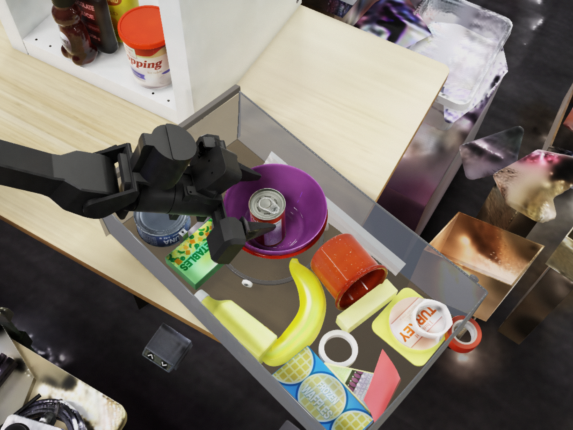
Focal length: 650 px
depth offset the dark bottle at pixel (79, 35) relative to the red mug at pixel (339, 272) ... 0.6 feet
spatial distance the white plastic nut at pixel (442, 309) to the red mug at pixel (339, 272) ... 0.5 feet
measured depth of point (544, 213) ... 4.5 feet
